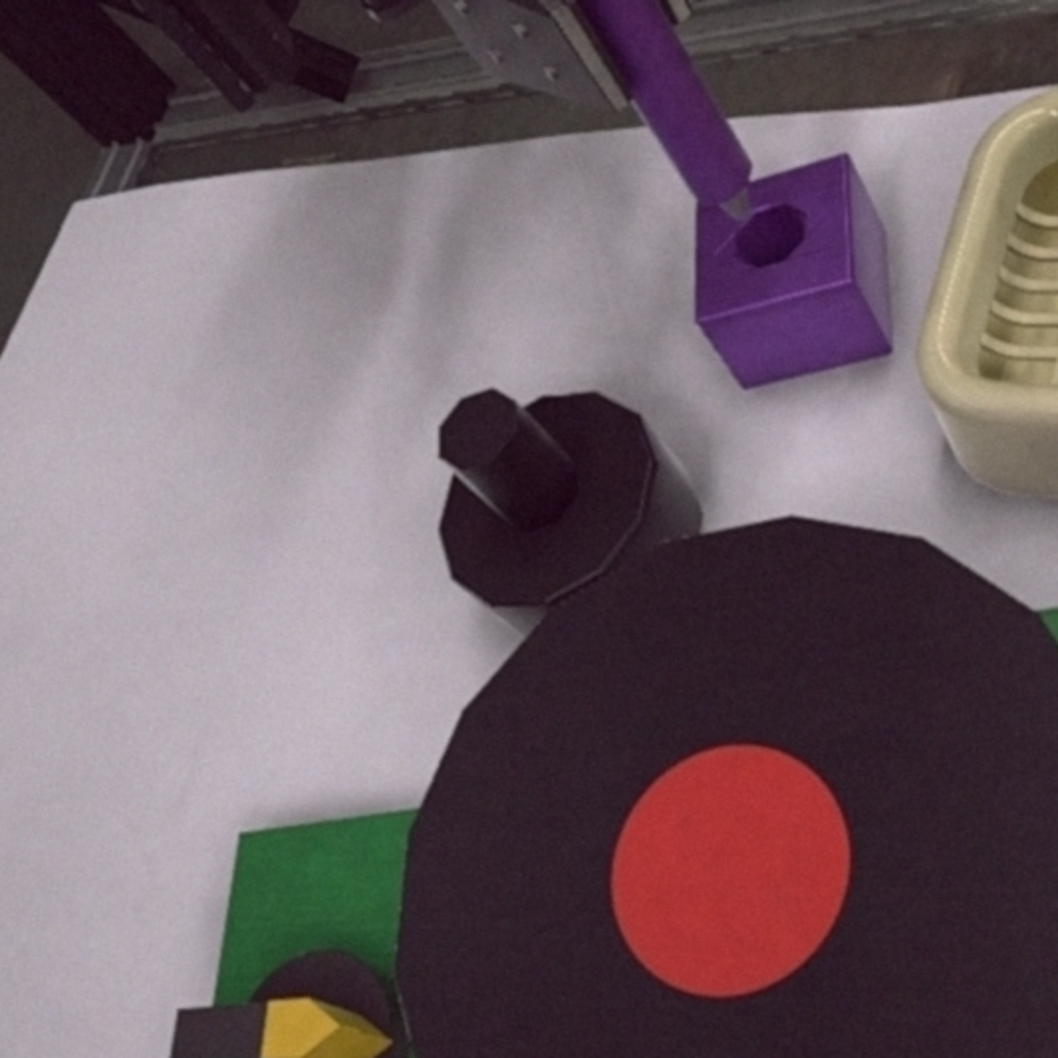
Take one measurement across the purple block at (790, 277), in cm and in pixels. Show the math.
True size ≈ 4.9 cm
Opposite edges: (766, 176), (814, 372)
Size in pixels = √((814 - 766)² + (372 - 176)²) = 202 px
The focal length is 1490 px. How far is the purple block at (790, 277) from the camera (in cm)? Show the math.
Distance from the camera = focal length × true size / size in pixels = 1490 × 4.9 / 202 = 36.1 cm
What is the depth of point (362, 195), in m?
0.486
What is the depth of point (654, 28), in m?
0.289
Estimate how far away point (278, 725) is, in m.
0.400
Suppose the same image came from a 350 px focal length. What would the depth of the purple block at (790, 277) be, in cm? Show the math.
Distance from the camera = focal length × true size / size in pixels = 350 × 4.9 / 202 = 8.5 cm
